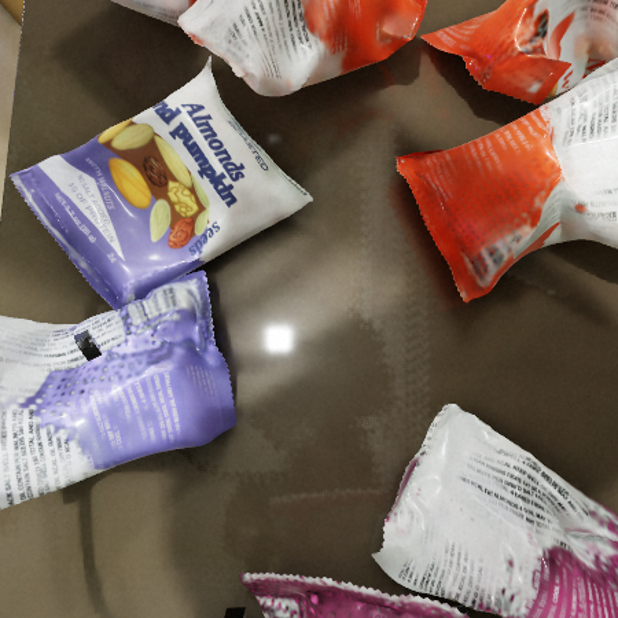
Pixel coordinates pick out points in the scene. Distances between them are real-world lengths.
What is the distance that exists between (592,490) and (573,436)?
0.081ft

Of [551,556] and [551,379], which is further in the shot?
[551,379]

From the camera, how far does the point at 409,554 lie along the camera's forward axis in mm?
143

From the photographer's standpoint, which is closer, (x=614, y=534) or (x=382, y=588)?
(x=614, y=534)

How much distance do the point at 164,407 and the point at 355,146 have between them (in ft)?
0.484

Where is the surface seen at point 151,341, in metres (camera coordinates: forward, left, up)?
(0.140, 0.062, -0.013)

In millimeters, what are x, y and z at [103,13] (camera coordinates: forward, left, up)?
(194, 107, 154)

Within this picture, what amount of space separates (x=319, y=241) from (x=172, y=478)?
128 mm

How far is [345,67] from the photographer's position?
16.1 cm

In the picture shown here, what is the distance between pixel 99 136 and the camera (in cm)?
14.8

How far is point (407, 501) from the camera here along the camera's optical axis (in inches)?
5.95

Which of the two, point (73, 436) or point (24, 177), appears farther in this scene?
point (24, 177)

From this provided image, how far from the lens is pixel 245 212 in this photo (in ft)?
0.504

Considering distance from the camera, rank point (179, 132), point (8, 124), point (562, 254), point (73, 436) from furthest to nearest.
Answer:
point (8, 124) → point (562, 254) → point (179, 132) → point (73, 436)

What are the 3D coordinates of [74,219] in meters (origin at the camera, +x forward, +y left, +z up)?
(0.152, 0.097, 0.037)

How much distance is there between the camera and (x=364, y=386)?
161 millimetres

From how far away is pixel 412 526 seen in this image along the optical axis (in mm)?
146

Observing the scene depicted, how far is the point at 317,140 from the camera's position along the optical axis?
179 mm

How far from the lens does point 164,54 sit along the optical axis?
0.189m

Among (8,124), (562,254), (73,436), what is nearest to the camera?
(73,436)

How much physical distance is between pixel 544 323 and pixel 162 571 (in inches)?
8.09

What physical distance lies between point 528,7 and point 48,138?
0.223 meters

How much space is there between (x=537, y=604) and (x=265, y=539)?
10.5cm
